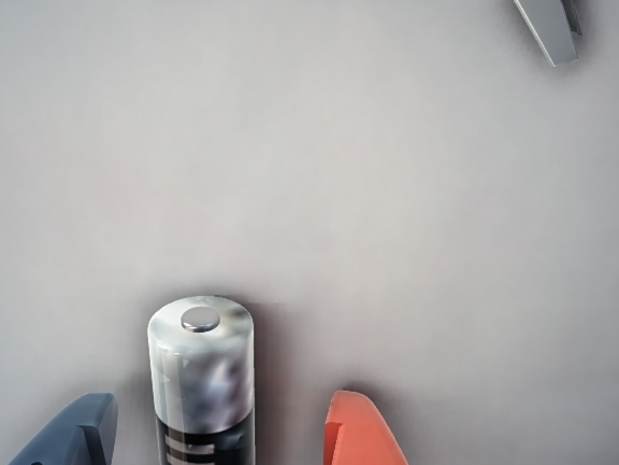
(1) Is my end effector aligned on the point at [197, 6] inside 2.4 cm?
Solution: No.
(2) Is my end effector aligned on the point at [168, 120] inside 2 cm?
Solution: No.
(3) How much distance separates the camera from the point at [197, 6] in cm? Number only.
Solution: 8.5
(4) How much more must the gripper move forward for its fingers to be level with the point at [168, 120] in cm? Number only.
Solution: 1.0
